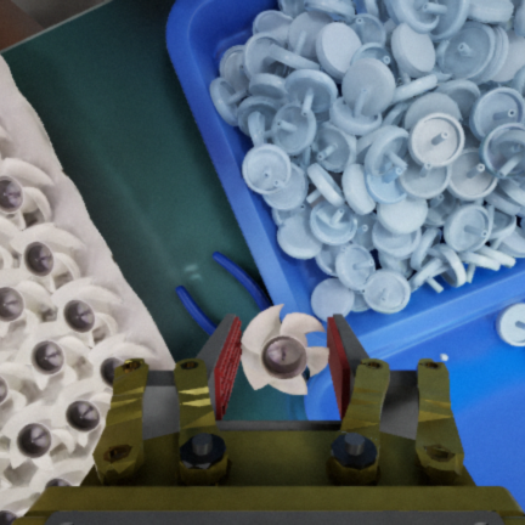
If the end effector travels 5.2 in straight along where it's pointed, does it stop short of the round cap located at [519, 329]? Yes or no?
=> No.
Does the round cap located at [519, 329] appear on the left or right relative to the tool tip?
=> right
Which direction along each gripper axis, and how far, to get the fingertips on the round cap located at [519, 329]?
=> Right 6.8 in, down 1.1 in and forward 3.0 in.
